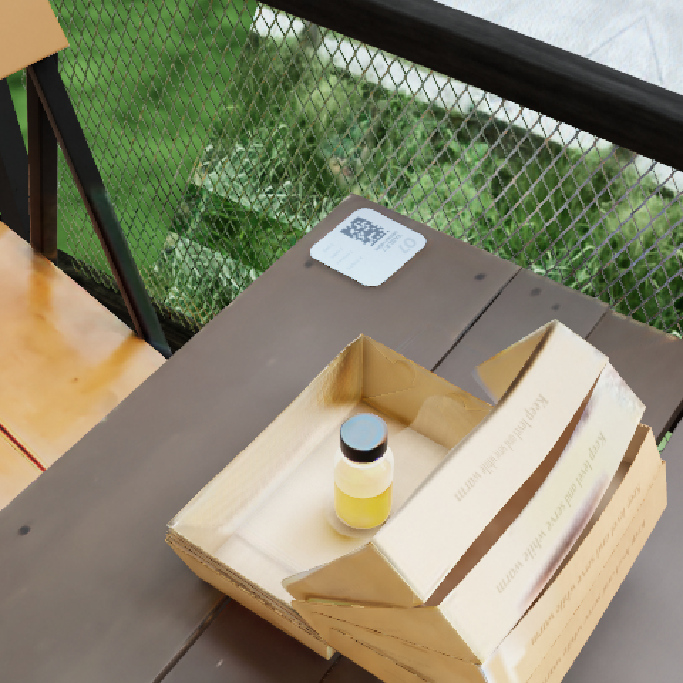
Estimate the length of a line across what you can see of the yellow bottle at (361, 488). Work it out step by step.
True span ~ 3.7 cm
Edge pixels: (334, 488), (392, 488)
Span in the image = 392 - 334 = 58 px
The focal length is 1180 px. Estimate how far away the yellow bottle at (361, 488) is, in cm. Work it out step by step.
Distance from the camera = focal length * true span / span in the image = 1180 * 3.7 / 58 = 75.3 cm
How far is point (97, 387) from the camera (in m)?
1.185
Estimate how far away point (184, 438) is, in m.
0.846
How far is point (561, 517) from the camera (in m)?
0.634
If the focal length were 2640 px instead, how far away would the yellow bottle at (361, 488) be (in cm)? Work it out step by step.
Distance from the camera = focal length * true span / span in the image = 2640 * 3.7 / 58 = 168.4 cm
